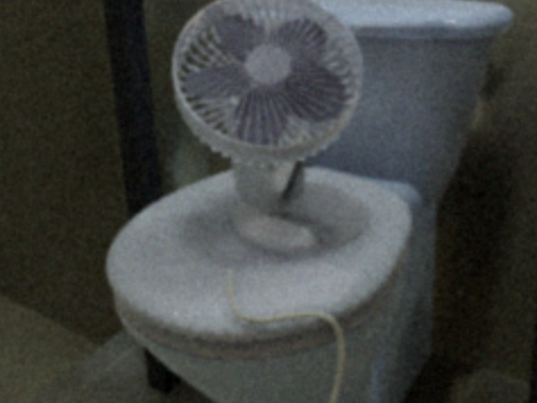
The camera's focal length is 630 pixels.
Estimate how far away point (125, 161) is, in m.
1.02
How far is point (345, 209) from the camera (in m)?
0.80
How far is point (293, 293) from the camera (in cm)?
67.0
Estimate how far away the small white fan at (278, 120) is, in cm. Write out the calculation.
Real size ≈ 17.8 cm
Edges: (185, 124), (350, 118)
Size in pixels = √((350 − 185)² + (124 − 118)²) = 165 px
Distance from the camera = focal length × real size / size in pixels = 630 × 17.8 / 165 = 68.0 cm
